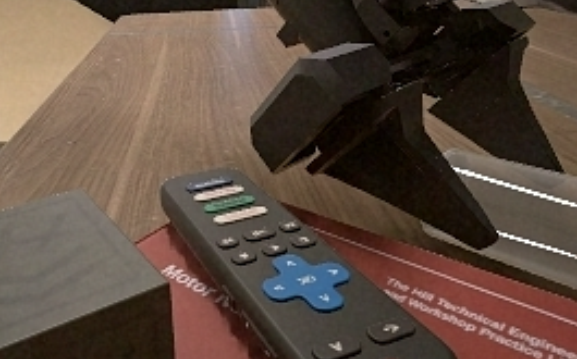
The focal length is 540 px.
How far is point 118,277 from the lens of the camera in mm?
116

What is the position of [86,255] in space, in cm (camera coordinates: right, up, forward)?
(-4.8, -1.8, 12.3)

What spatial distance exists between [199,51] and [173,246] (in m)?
0.540

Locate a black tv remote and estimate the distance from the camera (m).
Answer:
[318, 338], 0.155 m

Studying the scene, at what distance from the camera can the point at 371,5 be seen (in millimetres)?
261

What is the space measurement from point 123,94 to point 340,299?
42.7cm

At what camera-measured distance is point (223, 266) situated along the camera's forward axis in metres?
0.181

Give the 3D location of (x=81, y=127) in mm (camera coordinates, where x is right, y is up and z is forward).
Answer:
(-183, 45, 445)

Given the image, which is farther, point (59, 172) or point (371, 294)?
point (59, 172)

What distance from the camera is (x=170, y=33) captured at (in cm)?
83.3

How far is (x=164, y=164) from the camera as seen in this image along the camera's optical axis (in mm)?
382

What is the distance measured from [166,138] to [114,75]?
22.4 centimetres

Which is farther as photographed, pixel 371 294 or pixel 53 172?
pixel 53 172

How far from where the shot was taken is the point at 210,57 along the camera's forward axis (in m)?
0.681

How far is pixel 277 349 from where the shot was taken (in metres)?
0.154

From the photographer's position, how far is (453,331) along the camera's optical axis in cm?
19.1

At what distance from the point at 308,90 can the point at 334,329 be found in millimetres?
96
